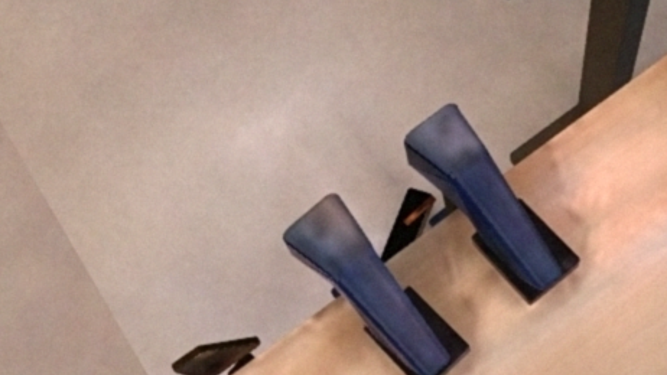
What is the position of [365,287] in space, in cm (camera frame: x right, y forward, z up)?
(1.1, 29.2, -3.4)

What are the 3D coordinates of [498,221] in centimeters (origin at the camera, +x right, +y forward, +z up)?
(5.7, 29.8, -1.2)

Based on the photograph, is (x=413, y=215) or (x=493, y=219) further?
(x=413, y=215)

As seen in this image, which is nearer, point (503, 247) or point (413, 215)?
point (503, 247)

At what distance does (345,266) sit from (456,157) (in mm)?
54

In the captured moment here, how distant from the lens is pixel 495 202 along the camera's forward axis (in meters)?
0.297

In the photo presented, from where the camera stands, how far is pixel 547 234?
12.46 inches

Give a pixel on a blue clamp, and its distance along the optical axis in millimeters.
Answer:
(495,208), 298 millimeters

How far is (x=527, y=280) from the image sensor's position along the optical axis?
0.304 metres

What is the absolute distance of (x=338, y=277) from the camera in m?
0.290

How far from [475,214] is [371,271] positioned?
42mm

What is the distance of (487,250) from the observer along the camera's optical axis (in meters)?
0.319

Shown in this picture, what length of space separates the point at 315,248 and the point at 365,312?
0.028 metres

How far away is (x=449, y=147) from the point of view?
0.300 m

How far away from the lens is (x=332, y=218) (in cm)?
30.0

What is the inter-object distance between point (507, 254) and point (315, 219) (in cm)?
6.9

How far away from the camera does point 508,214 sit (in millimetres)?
298
